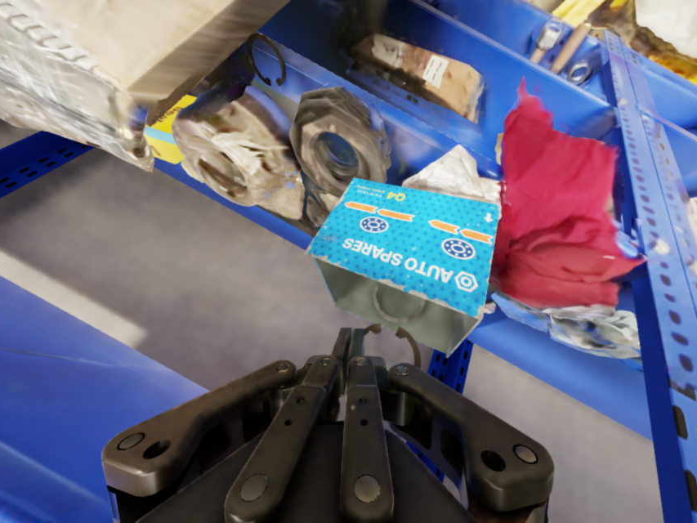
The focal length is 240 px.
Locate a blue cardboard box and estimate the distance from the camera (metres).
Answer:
[424,252], 0.195 metres

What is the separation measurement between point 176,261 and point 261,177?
42.8cm

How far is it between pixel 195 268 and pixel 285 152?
1.390 feet

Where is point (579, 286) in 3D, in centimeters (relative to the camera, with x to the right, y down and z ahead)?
(21.2, 2.2, 20.0)

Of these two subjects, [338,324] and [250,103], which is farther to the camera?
[338,324]

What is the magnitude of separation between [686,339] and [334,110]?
356 millimetres

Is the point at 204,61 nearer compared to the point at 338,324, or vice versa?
the point at 204,61

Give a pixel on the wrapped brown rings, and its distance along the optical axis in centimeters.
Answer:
(264, 172), 30.4 centimeters

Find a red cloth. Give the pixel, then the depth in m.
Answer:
(564, 225), 0.219 m

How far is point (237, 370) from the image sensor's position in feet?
1.719

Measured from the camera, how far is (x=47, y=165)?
598 millimetres

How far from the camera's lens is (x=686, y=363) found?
16.2cm

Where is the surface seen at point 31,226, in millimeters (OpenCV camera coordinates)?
(-672, -76, 593)

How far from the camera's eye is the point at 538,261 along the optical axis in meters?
0.200

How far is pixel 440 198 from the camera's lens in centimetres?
22.4

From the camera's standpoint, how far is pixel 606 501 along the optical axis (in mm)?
503

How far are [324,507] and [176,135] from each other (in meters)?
0.377

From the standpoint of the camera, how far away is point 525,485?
0.184 ft

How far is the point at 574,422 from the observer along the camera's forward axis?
0.569 meters

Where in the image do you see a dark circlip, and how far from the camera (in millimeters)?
(252,37), 256 millimeters

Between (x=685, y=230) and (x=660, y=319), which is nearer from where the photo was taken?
(x=660, y=319)
